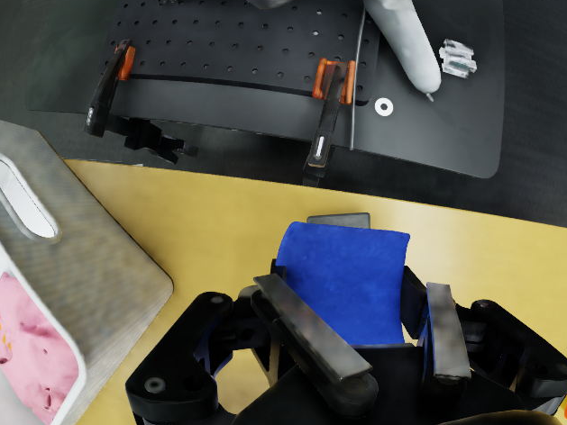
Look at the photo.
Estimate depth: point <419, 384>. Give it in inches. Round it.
3 in from the camera.
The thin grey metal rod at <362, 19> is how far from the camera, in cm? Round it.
It's 27 cm away.
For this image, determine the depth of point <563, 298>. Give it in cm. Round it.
Somewhere near 26 cm.
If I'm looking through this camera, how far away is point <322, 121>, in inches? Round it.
10 in.
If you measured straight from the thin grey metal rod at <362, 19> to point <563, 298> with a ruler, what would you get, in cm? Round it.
38 cm
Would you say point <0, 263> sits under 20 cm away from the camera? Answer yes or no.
no
